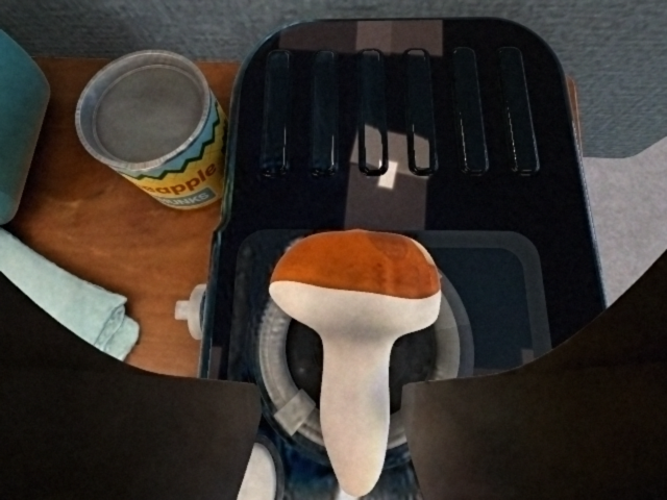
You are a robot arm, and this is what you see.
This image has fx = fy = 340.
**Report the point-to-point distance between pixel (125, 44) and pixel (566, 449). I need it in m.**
About 0.315 metres, straight-line.

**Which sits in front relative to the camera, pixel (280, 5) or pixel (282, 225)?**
Pixel (282, 225), by the look of it.

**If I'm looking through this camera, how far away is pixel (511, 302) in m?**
It's 0.144 metres away.

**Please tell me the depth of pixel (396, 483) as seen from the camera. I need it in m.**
Estimated at 0.129 metres.

